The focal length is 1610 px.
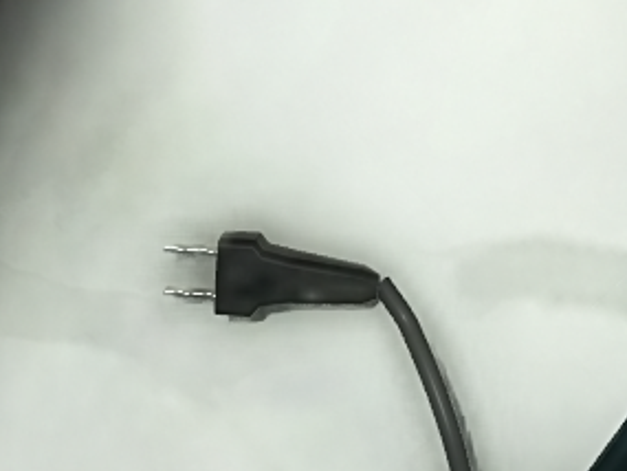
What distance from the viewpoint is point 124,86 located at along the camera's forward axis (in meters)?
0.458

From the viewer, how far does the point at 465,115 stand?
441 millimetres

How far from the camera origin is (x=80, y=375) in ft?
1.573

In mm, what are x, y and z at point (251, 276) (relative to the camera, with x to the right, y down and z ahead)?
(-17, 11, 447)

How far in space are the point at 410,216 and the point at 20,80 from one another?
11.7 cm

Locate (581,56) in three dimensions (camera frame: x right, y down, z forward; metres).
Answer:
(0.072, -0.048, 0.432)

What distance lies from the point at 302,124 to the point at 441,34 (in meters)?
0.046

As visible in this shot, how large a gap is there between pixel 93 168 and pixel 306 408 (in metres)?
0.092

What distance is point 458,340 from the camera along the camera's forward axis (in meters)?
0.455

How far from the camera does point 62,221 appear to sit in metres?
0.470

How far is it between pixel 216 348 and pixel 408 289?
5.9 cm

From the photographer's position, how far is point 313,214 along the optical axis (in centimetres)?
45.5

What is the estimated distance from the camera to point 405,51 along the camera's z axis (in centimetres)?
44.0

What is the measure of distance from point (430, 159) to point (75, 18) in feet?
0.350

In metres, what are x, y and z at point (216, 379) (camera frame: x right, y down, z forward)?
(-0.028, 0.042, 0.471)

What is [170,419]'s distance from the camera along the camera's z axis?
18.78 inches

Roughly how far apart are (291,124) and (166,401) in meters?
0.092

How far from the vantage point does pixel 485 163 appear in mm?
443
